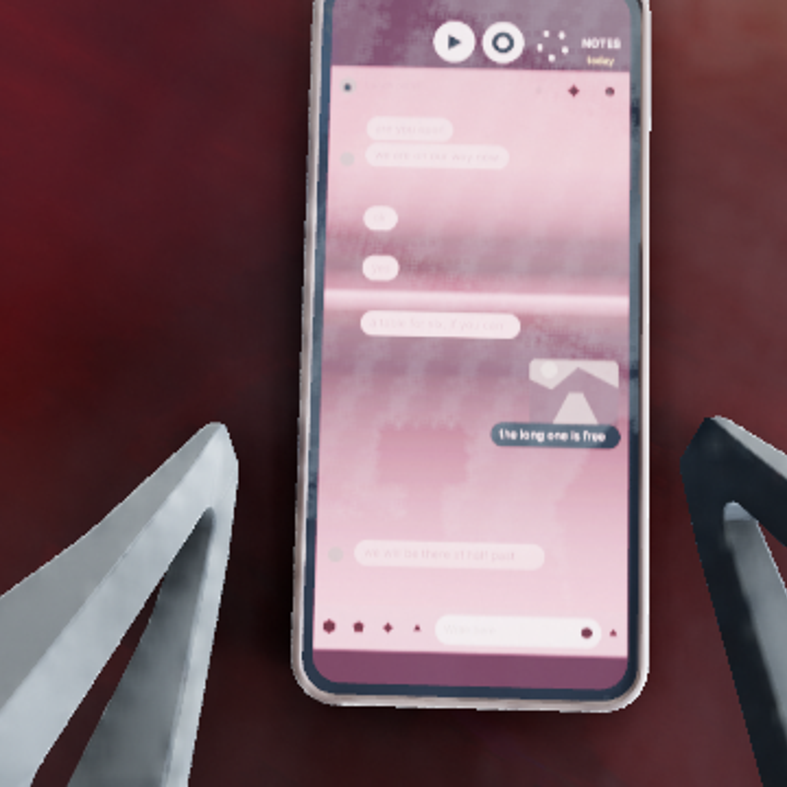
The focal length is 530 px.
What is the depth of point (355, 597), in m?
0.113
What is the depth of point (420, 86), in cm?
11.9
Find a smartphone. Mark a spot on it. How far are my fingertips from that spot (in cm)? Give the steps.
Where the fingertips would meet: pixel (458, 443), depth ≈ 10.2 cm
Smartphone: pixel (534, 405), depth ≈ 11.5 cm
Ahead = object depth - fingertip depth = 11.5 - 10.2 = 1.3 cm
Right of the fingertips ≈ 1.8 cm
Down from the fingertips ≈ -0.7 cm
Distance = sqrt(ahead^2 + right^2 + down^2) = sqrt(1.3^2 + 1.8^2 + (-0.7)^2) = 2.3 cm
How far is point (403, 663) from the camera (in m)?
0.113
